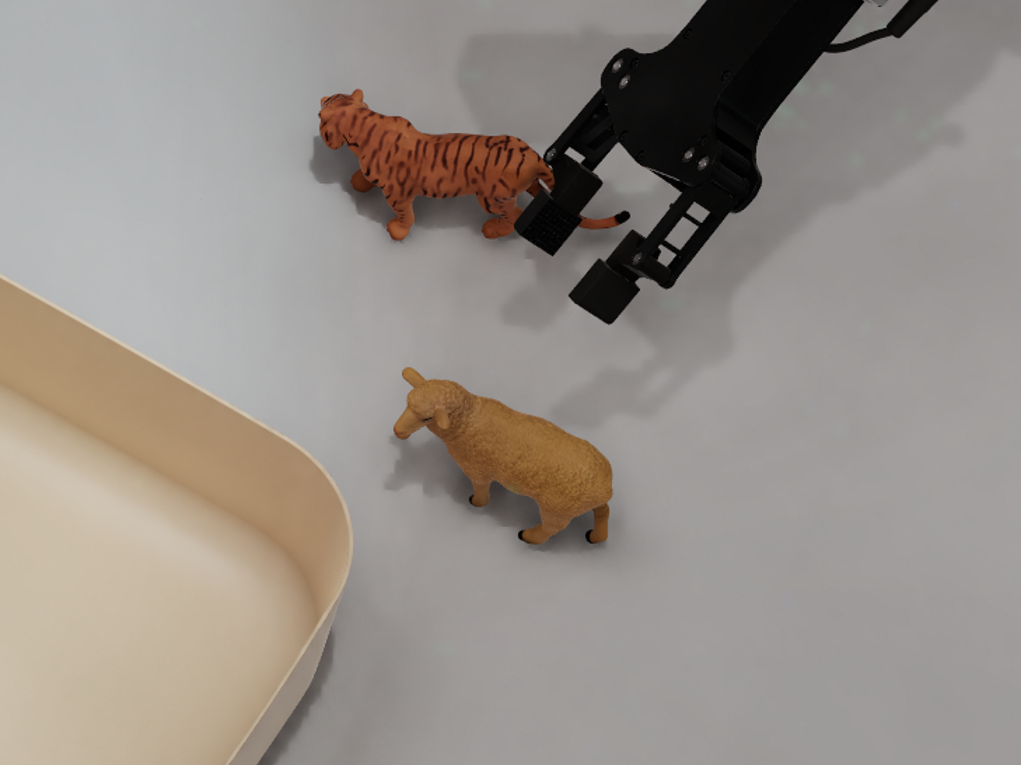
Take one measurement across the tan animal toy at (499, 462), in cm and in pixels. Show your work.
Physical span ≈ 9.1 cm
Edges: (402, 414), (609, 517)
Span in the image = √((609 - 402)² + (517 - 414)²) = 231 px
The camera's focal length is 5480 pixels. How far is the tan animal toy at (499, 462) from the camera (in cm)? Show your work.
Depth = focal length × physical span / span in the image = 5480 × 9.1 / 231 = 215.9 cm
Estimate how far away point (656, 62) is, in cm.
201.7
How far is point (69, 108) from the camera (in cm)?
213.9
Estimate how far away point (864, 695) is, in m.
2.041
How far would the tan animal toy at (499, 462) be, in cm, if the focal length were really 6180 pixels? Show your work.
Depth = focal length × physical span / span in the image = 6180 × 9.1 / 231 = 243.5 cm
